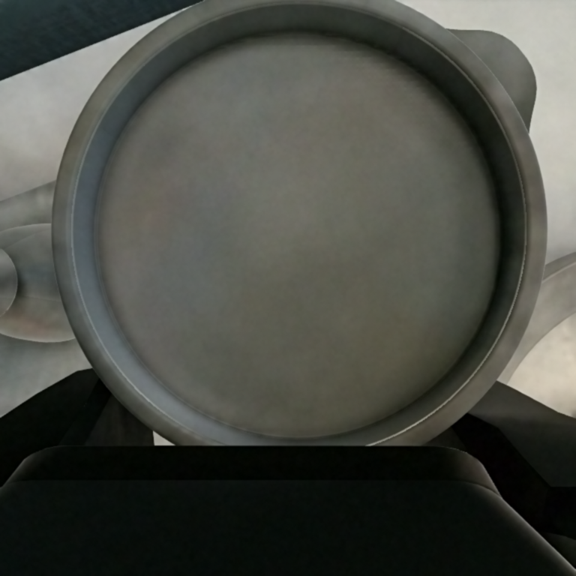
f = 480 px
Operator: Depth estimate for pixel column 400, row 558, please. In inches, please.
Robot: 0.7 in.
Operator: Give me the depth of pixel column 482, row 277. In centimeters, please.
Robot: About 6.9 cm.
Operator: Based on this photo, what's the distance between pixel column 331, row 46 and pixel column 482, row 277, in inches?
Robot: Around 1.5 in, point to point.
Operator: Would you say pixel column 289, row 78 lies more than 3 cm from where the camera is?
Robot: yes
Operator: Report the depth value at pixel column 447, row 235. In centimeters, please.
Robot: 6.9 cm or so.
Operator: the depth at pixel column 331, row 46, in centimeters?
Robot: Maybe 6.9 cm.
